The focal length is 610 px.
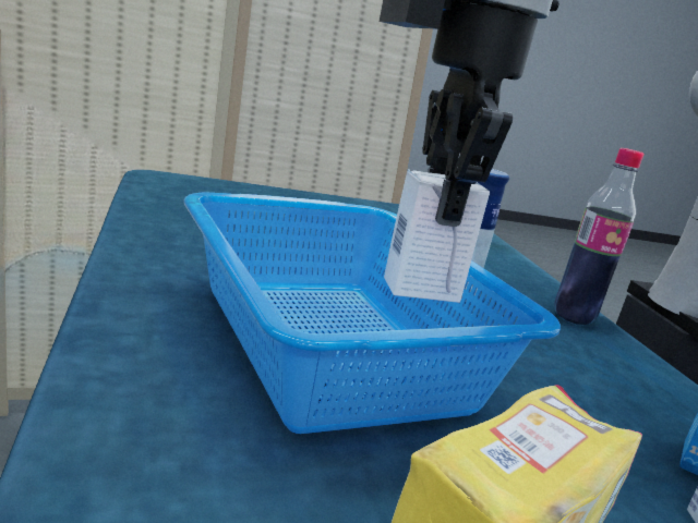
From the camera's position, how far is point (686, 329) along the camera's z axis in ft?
2.984

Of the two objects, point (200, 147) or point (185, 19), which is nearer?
point (185, 19)

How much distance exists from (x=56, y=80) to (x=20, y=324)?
0.580 meters

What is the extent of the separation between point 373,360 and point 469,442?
130 mm

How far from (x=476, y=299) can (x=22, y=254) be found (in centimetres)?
116.8

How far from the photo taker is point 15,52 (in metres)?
1.229

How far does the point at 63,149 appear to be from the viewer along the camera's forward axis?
1330 mm

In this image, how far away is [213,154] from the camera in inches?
56.36

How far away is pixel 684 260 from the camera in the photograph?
36.73 inches

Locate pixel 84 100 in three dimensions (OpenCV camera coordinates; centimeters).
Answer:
(-56.5, -34.3, 130.5)

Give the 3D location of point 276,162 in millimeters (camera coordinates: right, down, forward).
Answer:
(-176, -239, 1480)

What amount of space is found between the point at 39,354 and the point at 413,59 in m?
1.154

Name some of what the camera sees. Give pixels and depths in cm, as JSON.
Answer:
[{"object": "white drink carton", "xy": [441, 268], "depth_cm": 53.6}, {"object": "blue basket", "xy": [285, 365], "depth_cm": 44.7}, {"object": "soda bottle", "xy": [585, 277], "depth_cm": 81.1}]

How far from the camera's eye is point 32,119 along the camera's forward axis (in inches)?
50.62

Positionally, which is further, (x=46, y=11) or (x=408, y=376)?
(x=46, y=11)

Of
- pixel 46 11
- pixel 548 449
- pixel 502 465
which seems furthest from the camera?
pixel 46 11

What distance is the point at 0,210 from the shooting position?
1.333m

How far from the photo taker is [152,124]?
1367 mm
